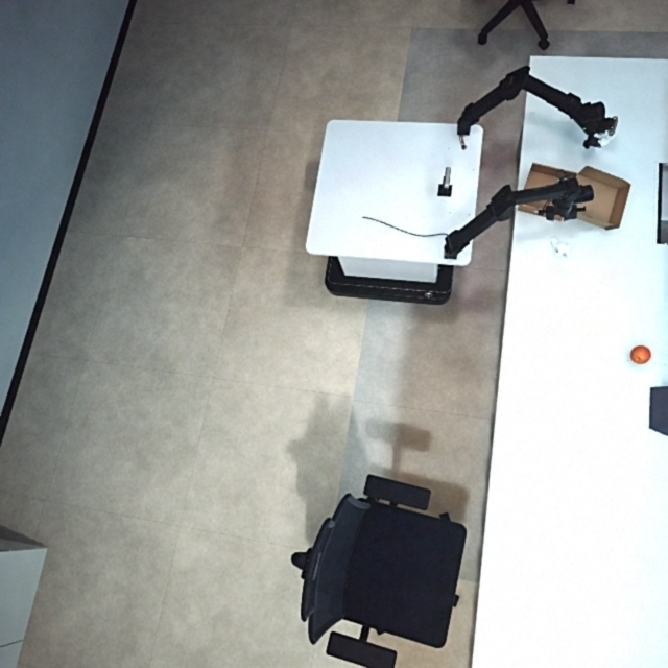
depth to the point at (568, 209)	2.30 m
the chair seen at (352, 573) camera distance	2.52 m
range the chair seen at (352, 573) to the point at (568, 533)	0.88 m
